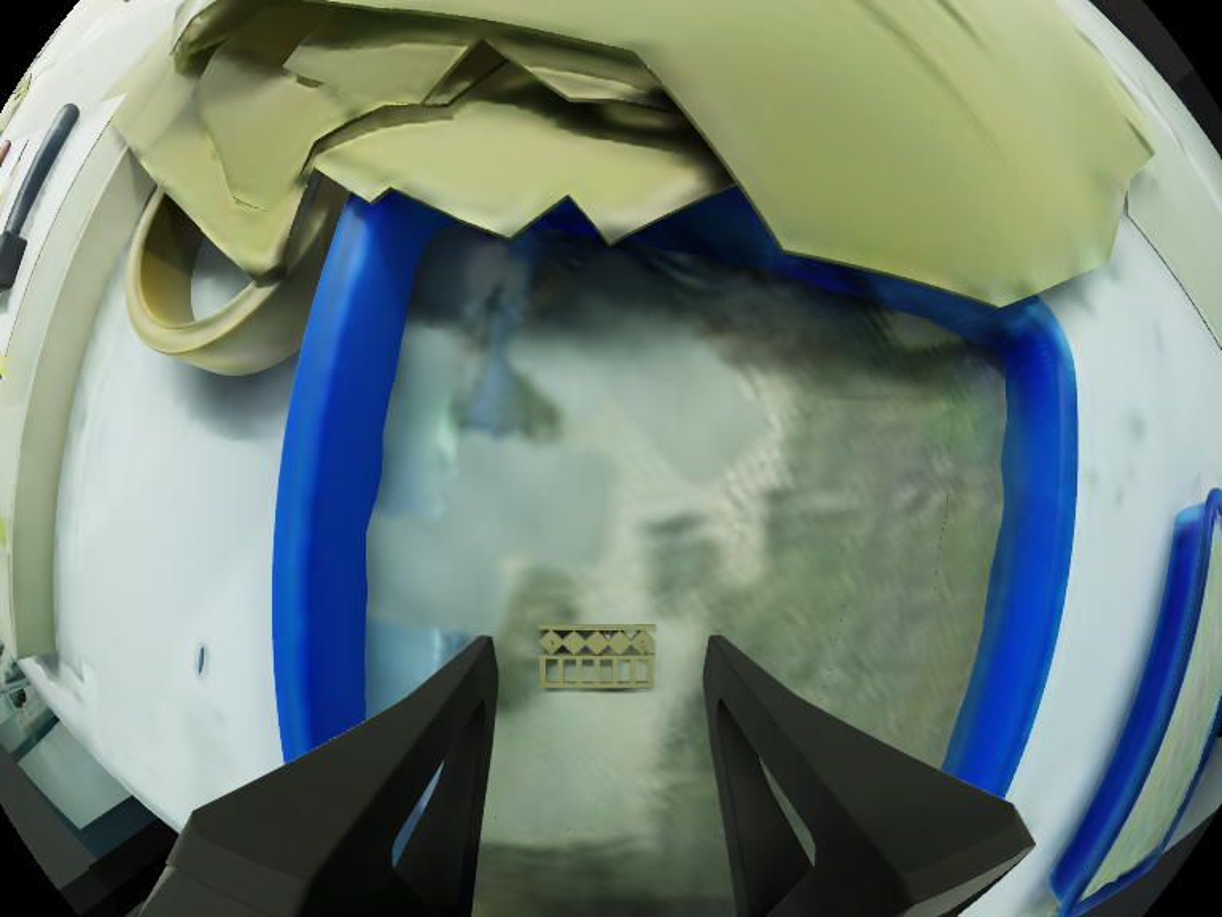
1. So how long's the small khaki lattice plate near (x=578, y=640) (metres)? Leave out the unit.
0.028
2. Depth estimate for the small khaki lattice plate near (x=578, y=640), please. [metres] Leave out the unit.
0.109
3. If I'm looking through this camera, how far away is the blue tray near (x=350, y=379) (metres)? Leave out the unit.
0.099
